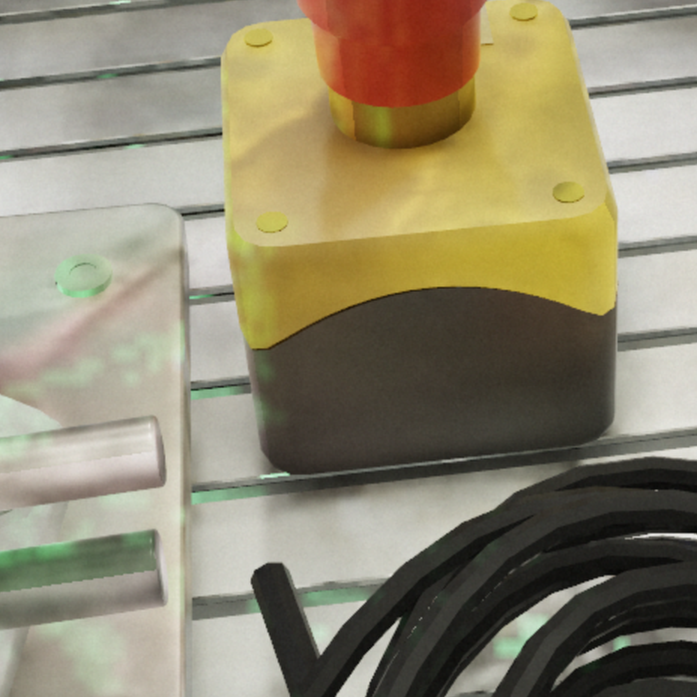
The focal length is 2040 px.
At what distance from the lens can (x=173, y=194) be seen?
486 mm

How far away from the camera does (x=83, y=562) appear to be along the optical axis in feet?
1.046

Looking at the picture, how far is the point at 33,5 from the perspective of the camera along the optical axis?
1.803ft

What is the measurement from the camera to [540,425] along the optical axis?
1.346 feet

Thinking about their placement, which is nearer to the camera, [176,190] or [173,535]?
[173,535]

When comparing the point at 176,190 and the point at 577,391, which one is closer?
the point at 577,391

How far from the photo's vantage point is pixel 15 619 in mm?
320

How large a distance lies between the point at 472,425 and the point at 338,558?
0.124 ft

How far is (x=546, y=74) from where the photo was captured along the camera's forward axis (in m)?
0.409

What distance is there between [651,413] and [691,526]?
0.074 m

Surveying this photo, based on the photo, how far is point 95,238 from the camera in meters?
0.452

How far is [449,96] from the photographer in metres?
0.389

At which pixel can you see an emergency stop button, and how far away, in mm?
(439, 295), 383 mm

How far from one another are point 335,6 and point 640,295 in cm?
11.6

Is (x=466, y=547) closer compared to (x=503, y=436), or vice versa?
(x=466, y=547)

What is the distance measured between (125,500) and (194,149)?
0.135 m

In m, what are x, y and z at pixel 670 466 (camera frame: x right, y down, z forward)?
(0.059, 0.022, 0.372)

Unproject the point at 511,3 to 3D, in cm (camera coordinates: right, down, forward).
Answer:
(3.4, -7.3, 42.8)
